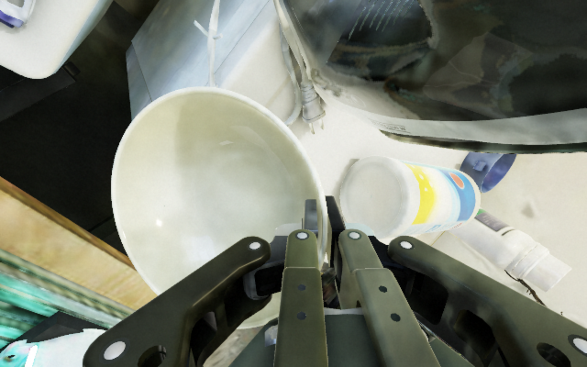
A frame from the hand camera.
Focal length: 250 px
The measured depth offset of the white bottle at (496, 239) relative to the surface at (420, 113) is 0.320 m.
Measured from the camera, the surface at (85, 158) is 1.079 m away.
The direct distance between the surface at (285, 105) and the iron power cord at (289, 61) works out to 0.044 m.
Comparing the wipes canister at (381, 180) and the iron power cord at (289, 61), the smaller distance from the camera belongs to the iron power cord.
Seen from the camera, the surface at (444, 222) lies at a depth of 0.355 m.
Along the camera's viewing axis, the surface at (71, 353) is 0.390 m out.
